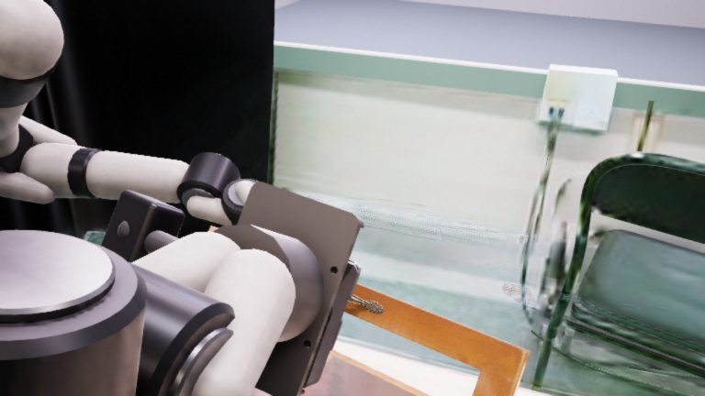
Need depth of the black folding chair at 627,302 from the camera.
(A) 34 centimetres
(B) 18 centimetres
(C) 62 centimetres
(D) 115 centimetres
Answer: D
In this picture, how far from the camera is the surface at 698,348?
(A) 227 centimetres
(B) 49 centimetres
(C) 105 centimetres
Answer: C
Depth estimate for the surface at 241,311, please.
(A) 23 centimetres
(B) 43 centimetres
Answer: A
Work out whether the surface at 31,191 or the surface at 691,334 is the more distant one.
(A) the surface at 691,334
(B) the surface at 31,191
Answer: A
